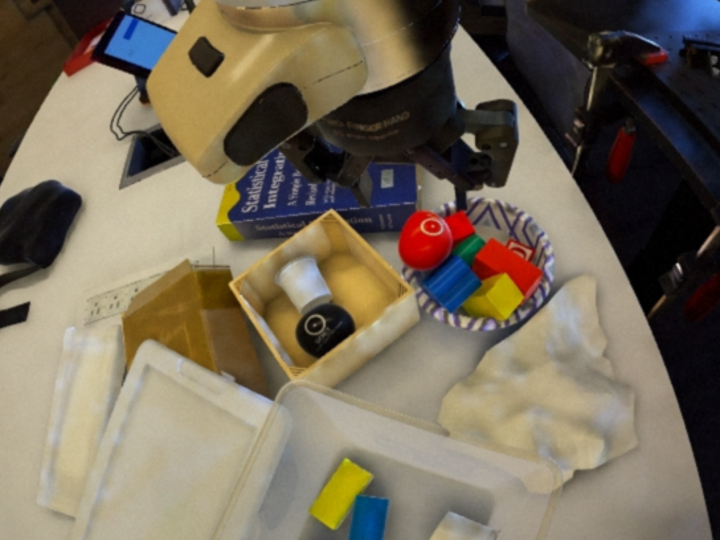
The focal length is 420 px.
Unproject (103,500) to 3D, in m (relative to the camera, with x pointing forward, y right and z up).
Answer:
(0.336, -0.266, -0.243)

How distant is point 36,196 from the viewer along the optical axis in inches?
24.60

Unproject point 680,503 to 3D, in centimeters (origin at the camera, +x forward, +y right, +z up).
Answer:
(26.3, 29.4, -21.3)

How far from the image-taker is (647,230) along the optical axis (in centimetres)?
119.9

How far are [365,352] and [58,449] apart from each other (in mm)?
401

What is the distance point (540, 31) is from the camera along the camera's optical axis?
0.768 m

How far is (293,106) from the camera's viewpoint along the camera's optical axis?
0.126 meters

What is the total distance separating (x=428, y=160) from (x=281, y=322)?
0.894 ft

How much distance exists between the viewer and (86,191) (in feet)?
2.200

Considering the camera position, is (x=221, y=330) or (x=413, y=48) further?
(x=221, y=330)

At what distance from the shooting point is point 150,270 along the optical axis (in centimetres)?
52.2

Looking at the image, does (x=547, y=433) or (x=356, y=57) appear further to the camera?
(x=547, y=433)

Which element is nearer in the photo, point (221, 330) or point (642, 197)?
point (221, 330)

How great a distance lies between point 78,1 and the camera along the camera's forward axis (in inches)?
43.58

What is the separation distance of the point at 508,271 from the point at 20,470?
66.4 cm

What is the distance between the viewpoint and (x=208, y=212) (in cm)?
55.7

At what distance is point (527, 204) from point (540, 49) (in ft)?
1.964
